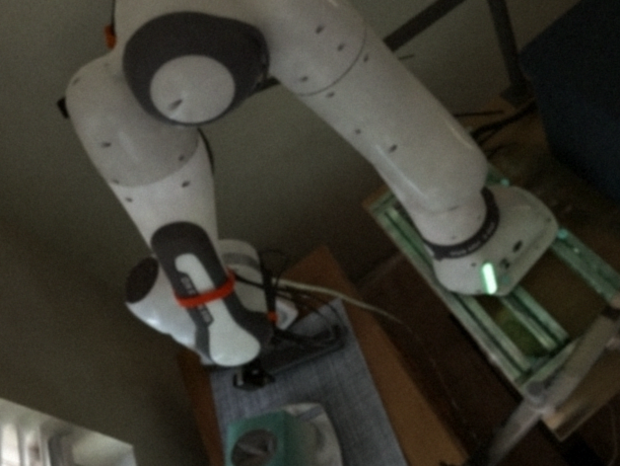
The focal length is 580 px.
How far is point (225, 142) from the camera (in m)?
1.389
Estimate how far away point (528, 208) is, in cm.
95.9
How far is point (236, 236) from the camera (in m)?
1.577
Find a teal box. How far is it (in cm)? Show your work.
Position in the image: (249, 436)
Opposite edges: (226, 453), (314, 460)
Span in the image = sqrt((314 - 226)^2 + (460 - 453)^2) = 88 px
Actual span: about 15.3 cm
Depth = focal length * actual span / span in the image = 580 * 15.3 / 88 = 100.8 cm
